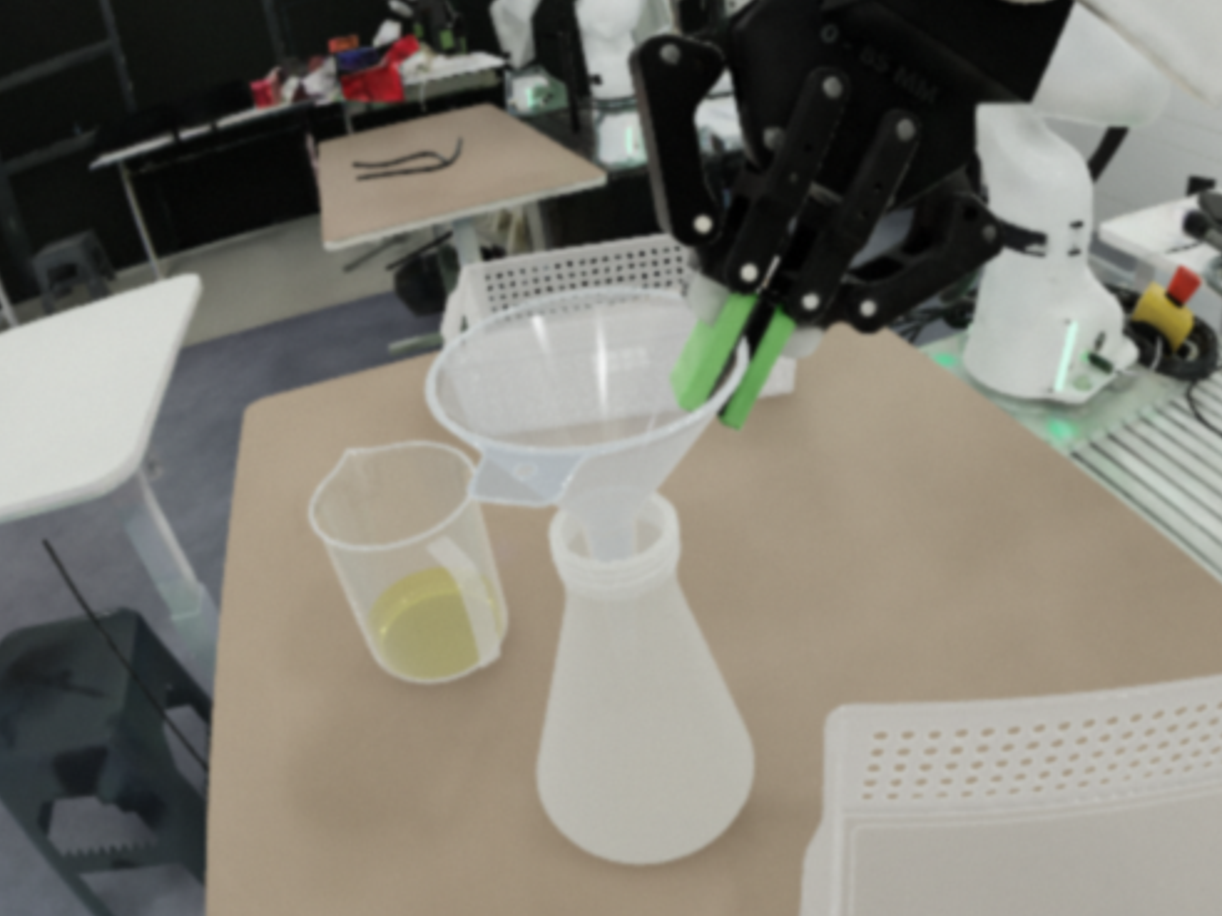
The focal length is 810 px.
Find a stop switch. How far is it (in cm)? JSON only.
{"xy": [1158, 312], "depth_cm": 73.8}
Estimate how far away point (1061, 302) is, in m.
0.682
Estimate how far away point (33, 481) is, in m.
0.726
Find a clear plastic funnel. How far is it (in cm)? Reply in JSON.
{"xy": [571, 357], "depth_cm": 28.8}
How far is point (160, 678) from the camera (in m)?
1.105
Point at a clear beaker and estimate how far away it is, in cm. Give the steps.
Pixel: (416, 521)
Edges: (381, 448), (435, 681)
Size in the image = √((435 - 381)² + (681 - 448)²) = 239 px
Actual size ≈ 13.7 cm
Depth = focal length · actual size / size in the image = 810 · 13.7 / 239 = 46.4 cm
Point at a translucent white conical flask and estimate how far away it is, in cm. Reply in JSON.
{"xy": [628, 718], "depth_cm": 28.5}
